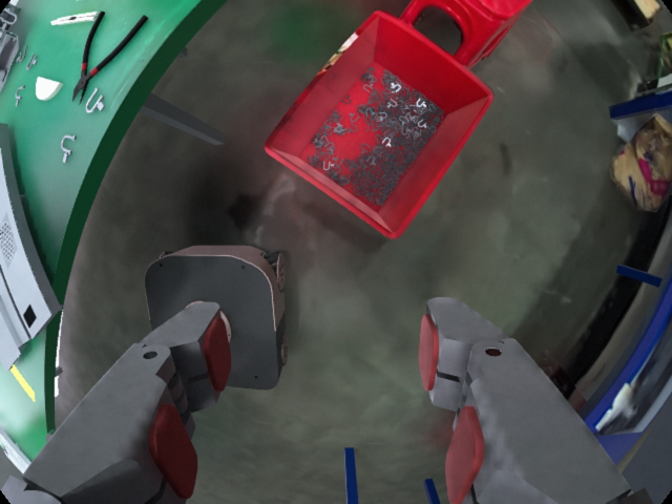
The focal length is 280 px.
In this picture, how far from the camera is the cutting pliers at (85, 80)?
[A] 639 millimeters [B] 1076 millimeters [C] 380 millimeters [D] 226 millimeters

[D]

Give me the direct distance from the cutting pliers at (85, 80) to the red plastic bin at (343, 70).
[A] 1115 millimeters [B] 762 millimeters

[B]

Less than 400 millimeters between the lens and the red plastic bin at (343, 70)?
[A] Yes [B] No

[B]

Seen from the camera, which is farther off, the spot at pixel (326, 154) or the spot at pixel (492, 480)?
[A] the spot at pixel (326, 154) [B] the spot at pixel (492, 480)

[A]

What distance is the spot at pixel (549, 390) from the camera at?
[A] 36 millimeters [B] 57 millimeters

[B]

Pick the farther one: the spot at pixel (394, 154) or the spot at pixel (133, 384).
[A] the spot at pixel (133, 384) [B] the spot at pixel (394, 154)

[B]

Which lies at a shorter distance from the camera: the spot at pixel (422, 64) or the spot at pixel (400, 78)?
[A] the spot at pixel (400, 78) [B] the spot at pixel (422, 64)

[B]

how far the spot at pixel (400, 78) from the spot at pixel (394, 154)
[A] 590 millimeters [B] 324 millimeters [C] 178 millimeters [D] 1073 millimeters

[B]

